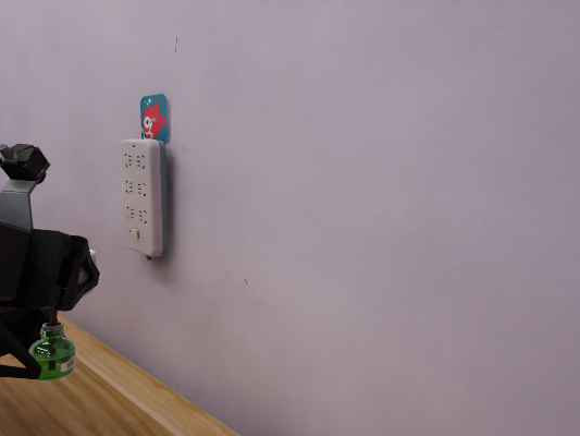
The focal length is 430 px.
### For this image, determine the depth of the white power strip at (148, 200).
The white power strip at (148, 200) sits about 0.648 metres away.

### For this image, determine the depth of the spot at pixel (219, 291).
The spot at pixel (219, 291) sits about 0.614 metres away.

### For this image, determine the depth of the green liquid bottle at (56, 358).
The green liquid bottle at (56, 358) sits about 0.488 metres away.

### For this image, determine the depth of the spot at pixel (350, 95).
The spot at pixel (350, 95) sits about 0.451 metres away.

### For this image, determine the depth of the spot at pixel (298, 304).
The spot at pixel (298, 304) sits about 0.518 metres away.

### For this image, determine the depth of the spot at pixel (172, 299).
The spot at pixel (172, 299) sits about 0.691 metres away.

### Give me the range from the camera to the spot at pixel (296, 294).
Approximately 0.520 metres.

### Could you estimate how far the spot at pixel (136, 344) is from the camera?
The depth is 0.773 metres.

